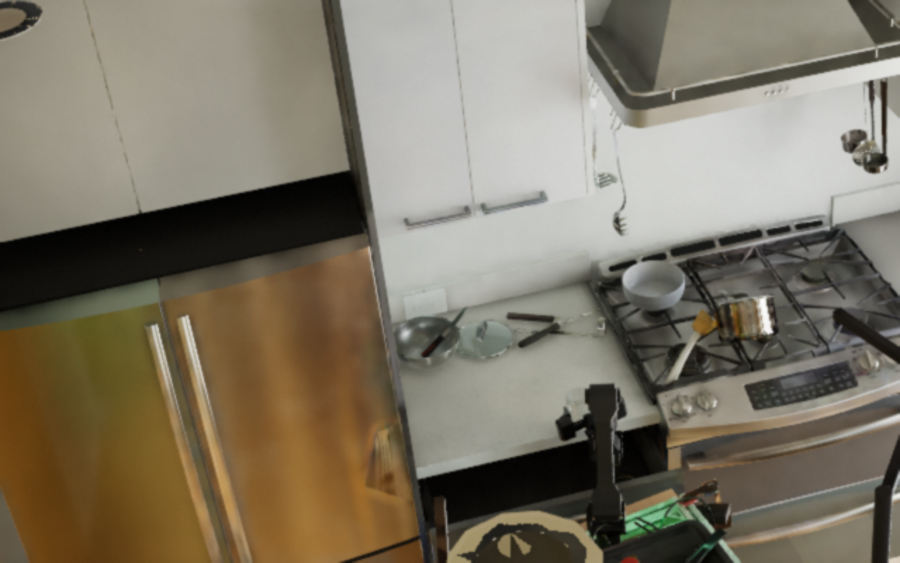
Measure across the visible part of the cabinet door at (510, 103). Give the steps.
Physical span ≈ 30.1 cm
Edges: (462, 109), (580, 96)
Apparent span = √((580 - 462)² + (109 - 96)²) = 119 px
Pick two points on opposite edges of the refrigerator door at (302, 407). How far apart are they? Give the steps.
Physical span ≈ 45.9 cm
Edges: (198, 430), (394, 388)
Apparent span = √((394 - 198)² + (430 - 388)²) = 200 px
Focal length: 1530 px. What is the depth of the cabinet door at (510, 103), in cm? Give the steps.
Depth = focal length · physical span / apparent span = 1530 · 30.1 / 119 = 387.0 cm
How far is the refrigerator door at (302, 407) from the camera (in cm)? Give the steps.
Depth = focal length · physical span / apparent span = 1530 · 45.9 / 200 = 351.1 cm
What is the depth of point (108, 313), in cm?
319.7
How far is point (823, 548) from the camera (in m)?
4.413
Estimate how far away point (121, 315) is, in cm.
320.7
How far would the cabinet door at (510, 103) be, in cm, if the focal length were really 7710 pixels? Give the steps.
Depth = focal length · physical span / apparent span = 7710 · 30.1 / 119 = 1950.2 cm
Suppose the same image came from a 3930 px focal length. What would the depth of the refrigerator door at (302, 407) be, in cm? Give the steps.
Depth = focal length · physical span / apparent span = 3930 · 45.9 / 200 = 901.9 cm
